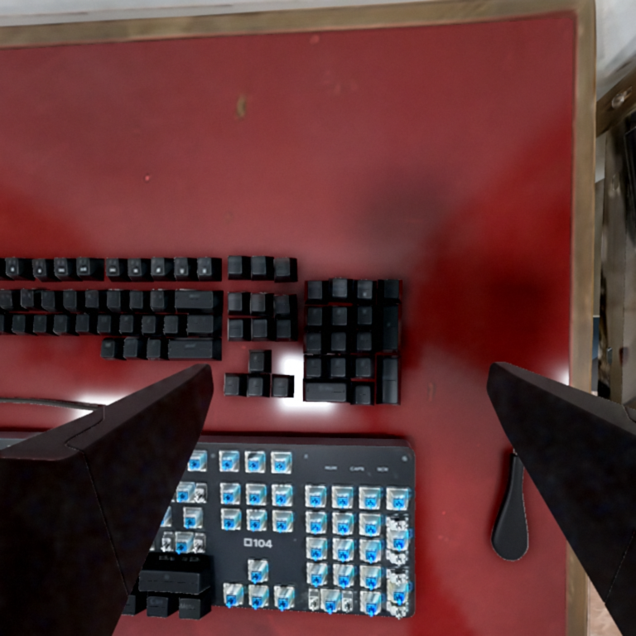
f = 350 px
The black keycap seen at (310,343) has a depth from the camera of 10.1 inches.
The estimated depth of the surface at (120,223) from the camera is 11.0 inches.
The distance from the camera to the surface at (204,224) is 10.8 inches.
The range from the camera to the surface at (358,169) is 10.4 inches.
Along the camera's viewing axis, the surface at (268,442) is 10.0 inches out.
The distance between the lens and the surface at (469,267) is 10.1 inches.
The depth at the surface at (522,91) is 9.9 inches.
The z-distance from the camera to the surface at (82,346) is 11.1 inches.
